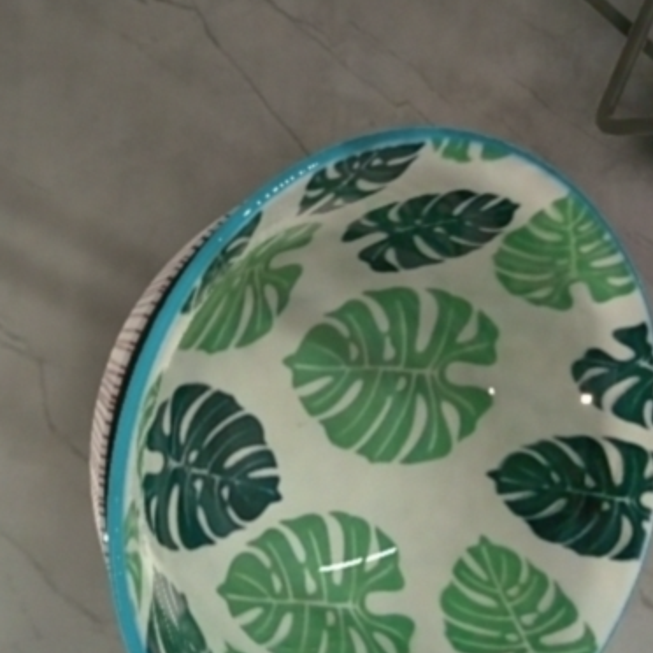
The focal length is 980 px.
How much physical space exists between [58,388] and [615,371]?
0.389 ft

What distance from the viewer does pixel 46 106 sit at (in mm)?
205

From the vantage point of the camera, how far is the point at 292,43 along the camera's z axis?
0.770ft

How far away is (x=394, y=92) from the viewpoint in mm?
252

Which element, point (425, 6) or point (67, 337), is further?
point (425, 6)

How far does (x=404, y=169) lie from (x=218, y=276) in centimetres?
4.0

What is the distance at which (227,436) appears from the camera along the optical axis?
0.670 feet

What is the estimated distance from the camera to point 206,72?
8.81 inches

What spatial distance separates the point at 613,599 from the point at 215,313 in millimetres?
100

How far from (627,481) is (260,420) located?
0.077 m

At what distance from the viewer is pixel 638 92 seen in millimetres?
297

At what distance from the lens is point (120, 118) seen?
214mm

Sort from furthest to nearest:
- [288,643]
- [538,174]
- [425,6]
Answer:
[425,6] > [288,643] > [538,174]

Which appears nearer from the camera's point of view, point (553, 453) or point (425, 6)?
point (553, 453)

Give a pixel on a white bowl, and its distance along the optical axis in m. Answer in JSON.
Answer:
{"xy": [327, 394], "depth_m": 0.217}

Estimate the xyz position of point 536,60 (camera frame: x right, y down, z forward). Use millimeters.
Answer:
(58, -74, 275)

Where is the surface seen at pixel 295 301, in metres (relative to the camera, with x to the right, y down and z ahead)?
(-0.007, -0.005, 0.208)

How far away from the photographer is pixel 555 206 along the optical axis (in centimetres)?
19.0
